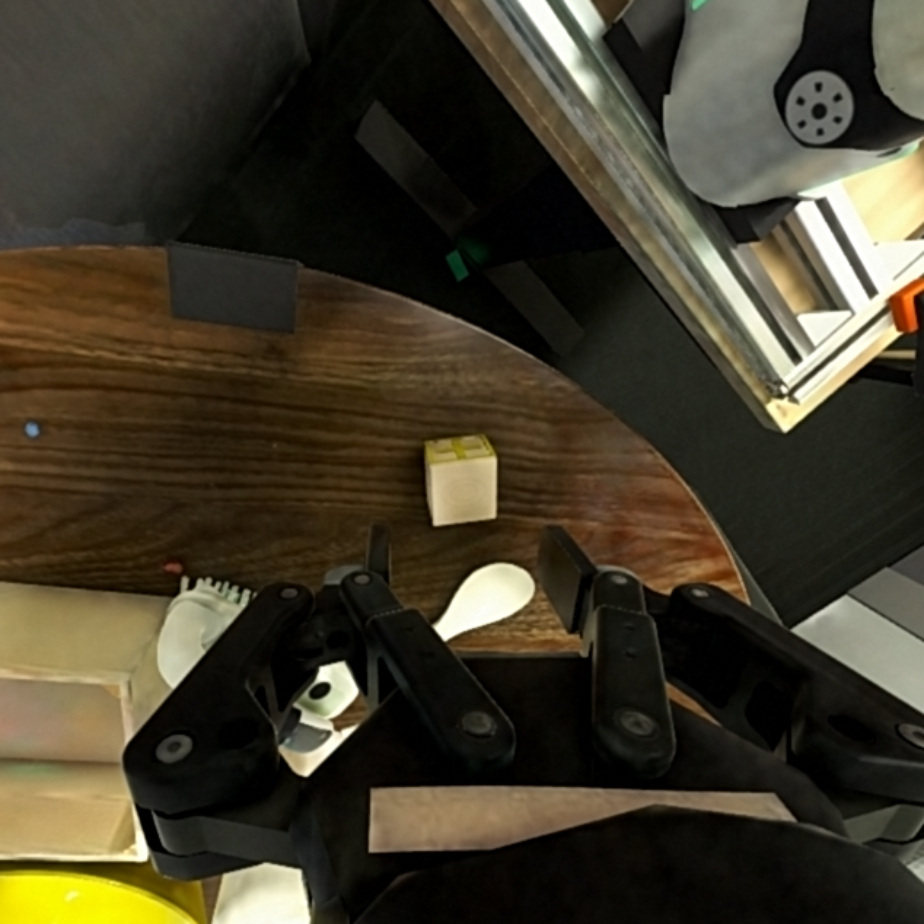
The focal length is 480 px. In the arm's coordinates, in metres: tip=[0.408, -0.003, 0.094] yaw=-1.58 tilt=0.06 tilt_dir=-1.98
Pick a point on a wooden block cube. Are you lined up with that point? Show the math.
Wooden block cube: pixel (468, 480)
Spot straight below the gripper: (444, 499)
Error right in the image ≈ 0.010 m
Error up in the image ≈ 0.008 m
Image right, in the arm's axes = (cos(yaw), sin(yaw)) = (cos(-1.58), sin(-1.58)) = (-0.009, -1.000)
Image up, in the arm's axes = (-sin(yaw), cos(yaw)) = (1.000, -0.009)
Move = error right × image right + error up × image up = 0.010 × (-0.009, -1.000) + 0.008 × (1.000, -0.009) = (0.008, -0.010) m
Target = tip + move = (0.408, -0.003) + (0.008, -0.010) = (0.416, -0.013) m
Distance to move = √(0.008² + (-0.010)²) = 0.013 m
Lined up (within 0.02 m)? 0.013 < 0.02, so yes
